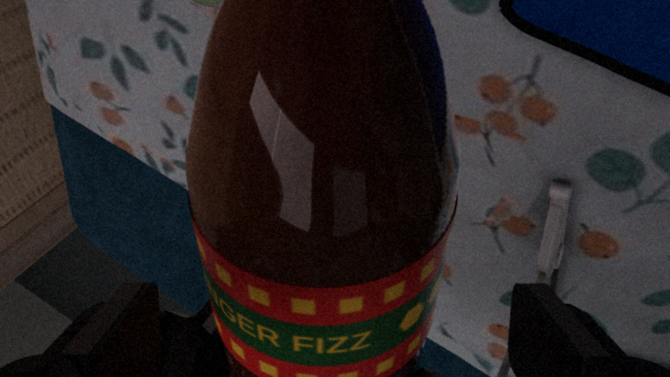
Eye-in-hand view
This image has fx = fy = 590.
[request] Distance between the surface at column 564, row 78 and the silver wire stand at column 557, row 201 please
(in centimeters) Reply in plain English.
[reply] roughly 8.4 centimeters
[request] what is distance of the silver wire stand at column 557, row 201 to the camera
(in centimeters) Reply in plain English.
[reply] 38.6 centimeters, roughly.
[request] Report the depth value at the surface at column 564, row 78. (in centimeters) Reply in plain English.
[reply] 34.4 centimeters, roughly.
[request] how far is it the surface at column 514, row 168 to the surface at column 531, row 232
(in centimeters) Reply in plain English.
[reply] The distance is about 5.6 centimeters.
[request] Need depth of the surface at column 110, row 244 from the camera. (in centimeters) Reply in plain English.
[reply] 83.0 centimeters from the camera.
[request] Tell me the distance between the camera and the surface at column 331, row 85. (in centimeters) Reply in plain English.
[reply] Depth: 10.0 centimeters.
